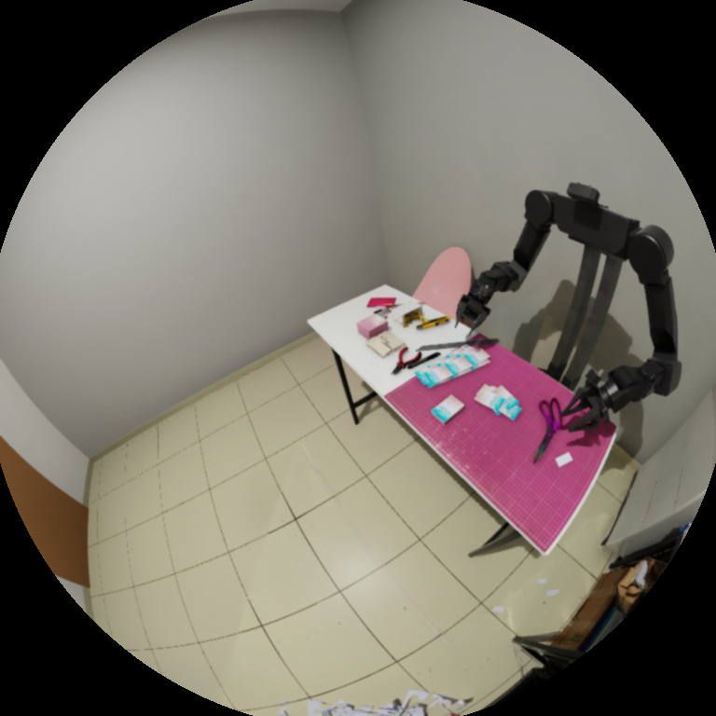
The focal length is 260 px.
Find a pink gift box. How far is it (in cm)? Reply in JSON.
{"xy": [369, 331], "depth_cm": 92.3}
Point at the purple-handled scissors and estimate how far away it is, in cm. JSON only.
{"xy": [542, 449], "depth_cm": 49.6}
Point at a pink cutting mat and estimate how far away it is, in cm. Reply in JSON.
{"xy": [530, 488], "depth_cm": 44.2}
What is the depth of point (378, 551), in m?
0.987
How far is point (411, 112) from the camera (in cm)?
113.9
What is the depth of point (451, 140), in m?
1.083
